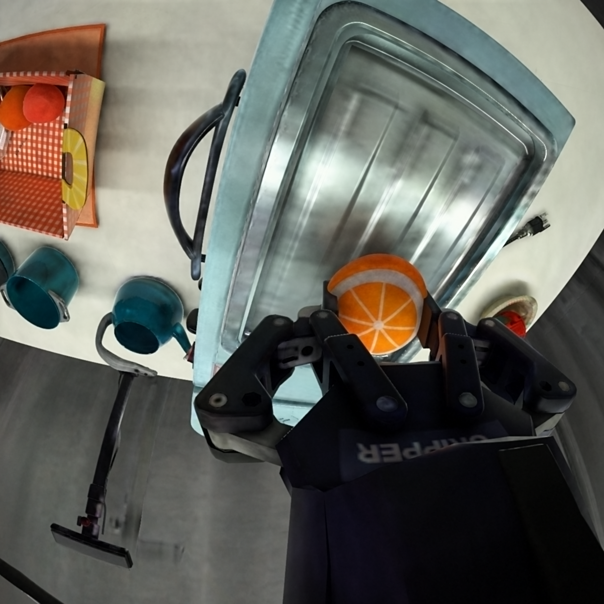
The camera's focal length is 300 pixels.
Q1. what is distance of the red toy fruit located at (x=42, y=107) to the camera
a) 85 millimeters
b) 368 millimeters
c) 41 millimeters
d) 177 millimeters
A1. d

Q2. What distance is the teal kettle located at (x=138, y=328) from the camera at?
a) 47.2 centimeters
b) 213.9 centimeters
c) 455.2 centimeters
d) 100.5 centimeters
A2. a

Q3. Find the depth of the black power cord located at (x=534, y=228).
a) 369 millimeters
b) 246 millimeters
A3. a

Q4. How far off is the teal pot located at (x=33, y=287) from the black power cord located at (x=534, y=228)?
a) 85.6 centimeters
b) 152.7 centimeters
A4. a

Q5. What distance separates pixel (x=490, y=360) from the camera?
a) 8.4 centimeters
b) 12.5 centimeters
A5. b

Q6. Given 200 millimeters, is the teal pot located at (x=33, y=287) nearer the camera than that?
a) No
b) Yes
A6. a

